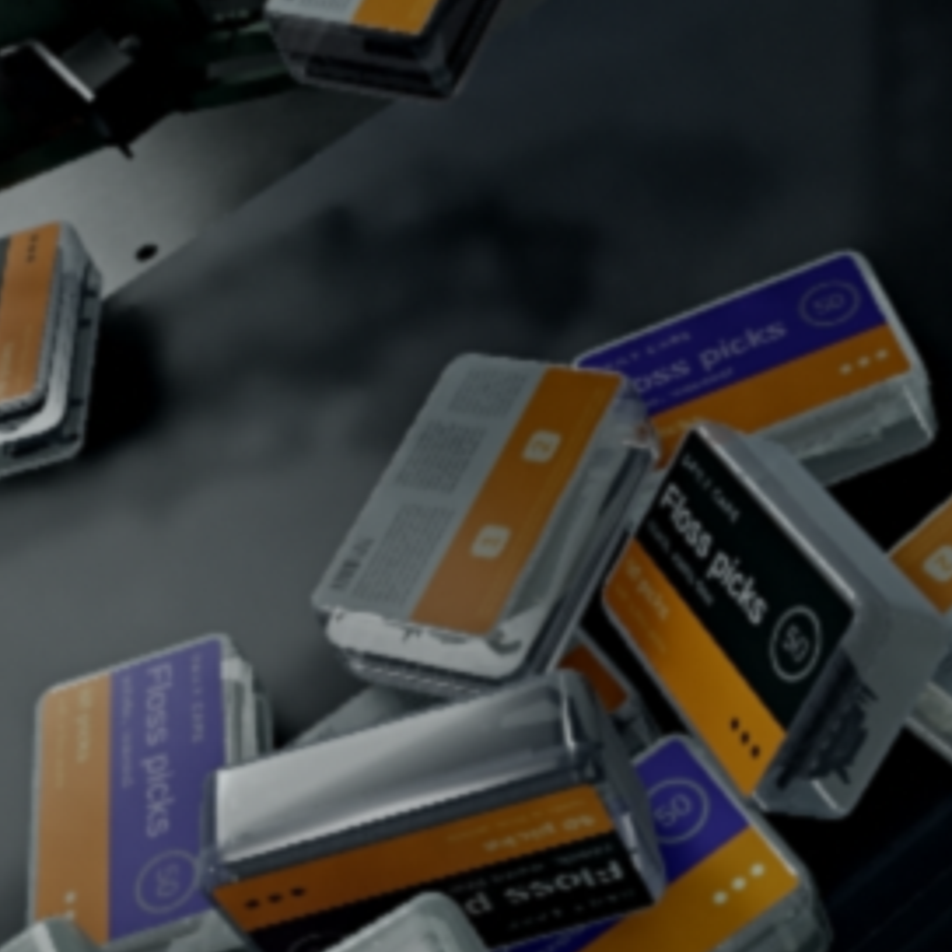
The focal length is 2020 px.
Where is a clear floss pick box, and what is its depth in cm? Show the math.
Position in the image: (495, 498)
Edge pixels: (406, 689), (566, 367)
Size in the image = √((566 - 406)² + (689 - 367)²) = 360 px
Real size ≈ 9.0 cm
Distance = focal length × real size / size in the image = 2020 × 9.0 / 360 = 50.5 cm
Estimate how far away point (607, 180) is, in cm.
65.2
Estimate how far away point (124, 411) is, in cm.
64.4
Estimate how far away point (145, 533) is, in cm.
60.4
